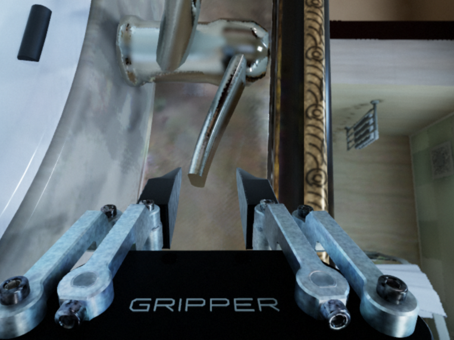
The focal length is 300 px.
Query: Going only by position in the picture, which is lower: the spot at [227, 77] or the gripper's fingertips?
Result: the gripper's fingertips
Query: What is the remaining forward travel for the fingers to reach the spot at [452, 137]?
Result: ~11.0 centimetres
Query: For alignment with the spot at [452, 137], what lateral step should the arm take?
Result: 22.9 centimetres right
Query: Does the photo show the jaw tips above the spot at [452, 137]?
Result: no
